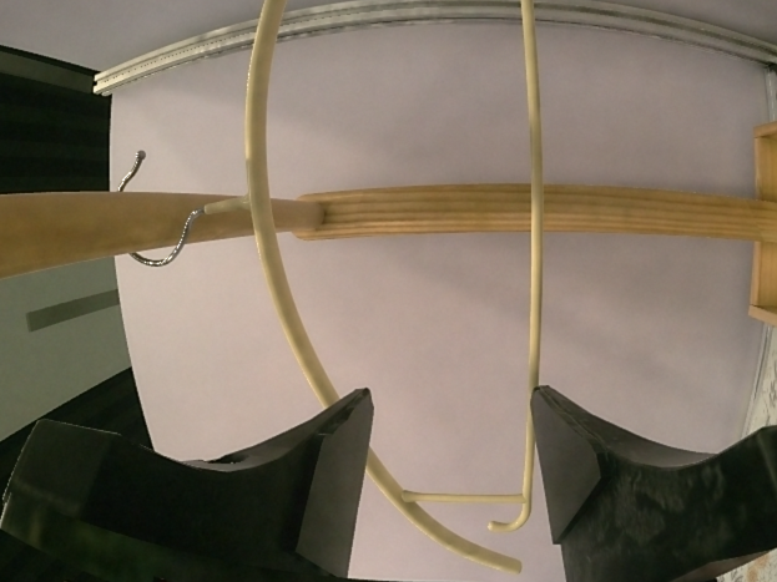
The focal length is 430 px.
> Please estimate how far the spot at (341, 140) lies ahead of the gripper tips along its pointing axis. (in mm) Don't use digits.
three hundred eighty-one millimetres
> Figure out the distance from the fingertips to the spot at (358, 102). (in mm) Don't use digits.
four hundred twenty millimetres
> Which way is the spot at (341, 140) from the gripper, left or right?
left
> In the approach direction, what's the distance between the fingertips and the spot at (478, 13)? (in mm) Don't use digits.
four hundred thirty-three millimetres
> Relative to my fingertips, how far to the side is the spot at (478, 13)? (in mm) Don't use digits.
right: thirty-two millimetres
